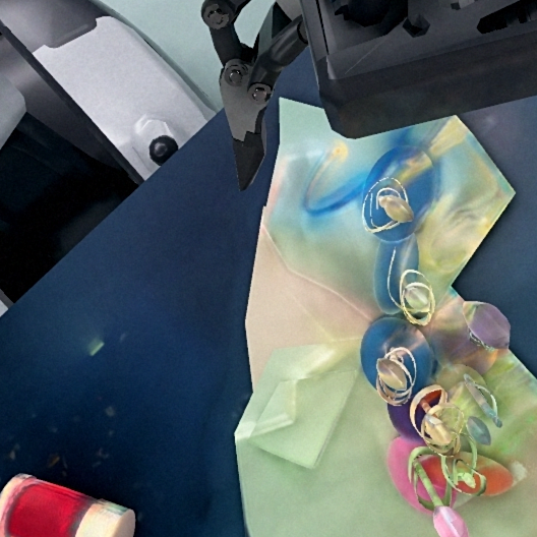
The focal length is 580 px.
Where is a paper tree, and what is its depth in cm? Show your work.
Position in the image: (394, 347)
Endpoints: (368, 379), (423, 335)
Size in the image = √((423 − 368)² + (379 − 335)²) = 70 px
Real size ≈ 5.0 cm
Distance = focal length × real size / size in the image = 580 × 5.0 / 70 = 41.4 cm
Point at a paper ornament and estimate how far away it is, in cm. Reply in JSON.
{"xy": [449, 520], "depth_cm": 29.6}
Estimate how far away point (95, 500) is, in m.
0.425
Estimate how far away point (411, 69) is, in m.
0.103
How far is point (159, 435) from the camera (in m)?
0.445
